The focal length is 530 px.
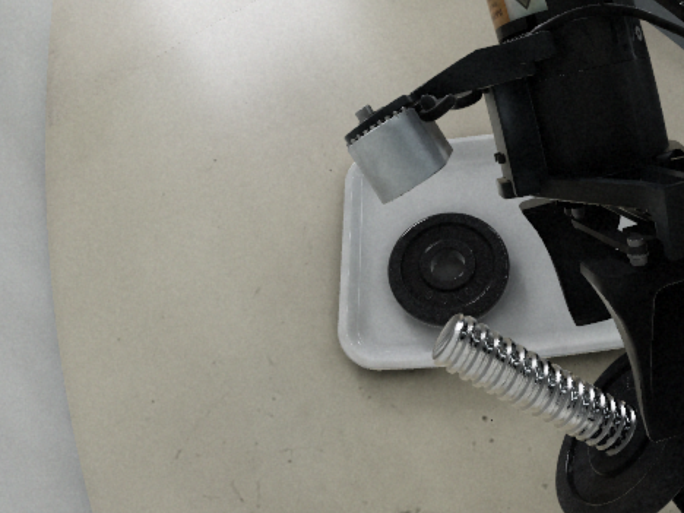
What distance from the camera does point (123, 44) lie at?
0.70 meters

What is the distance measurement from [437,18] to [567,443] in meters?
0.47

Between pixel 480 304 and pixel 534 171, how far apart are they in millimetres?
202

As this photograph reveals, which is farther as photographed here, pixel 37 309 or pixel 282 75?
pixel 282 75

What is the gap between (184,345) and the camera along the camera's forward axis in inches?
17.27

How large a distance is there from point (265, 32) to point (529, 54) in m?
0.53

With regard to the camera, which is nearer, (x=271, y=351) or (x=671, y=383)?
(x=671, y=383)

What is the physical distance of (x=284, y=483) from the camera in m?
0.36

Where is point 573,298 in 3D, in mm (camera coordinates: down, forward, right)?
(24, 254, 119)

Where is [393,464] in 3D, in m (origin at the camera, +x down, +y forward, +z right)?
(0.146, 0.350, 0.035)

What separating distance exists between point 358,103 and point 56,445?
1.416ft

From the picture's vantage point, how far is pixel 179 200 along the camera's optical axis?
518mm

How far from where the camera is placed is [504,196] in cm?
18.9

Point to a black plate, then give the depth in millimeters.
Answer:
(424, 253), 396 millimeters

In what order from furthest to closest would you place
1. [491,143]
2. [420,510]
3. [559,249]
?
[491,143], [420,510], [559,249]

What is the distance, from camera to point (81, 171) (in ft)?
1.93

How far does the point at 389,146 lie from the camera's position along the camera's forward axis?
151 mm

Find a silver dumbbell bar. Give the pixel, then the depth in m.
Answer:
(550, 389), 0.200 m

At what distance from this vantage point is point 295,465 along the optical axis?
0.37 metres
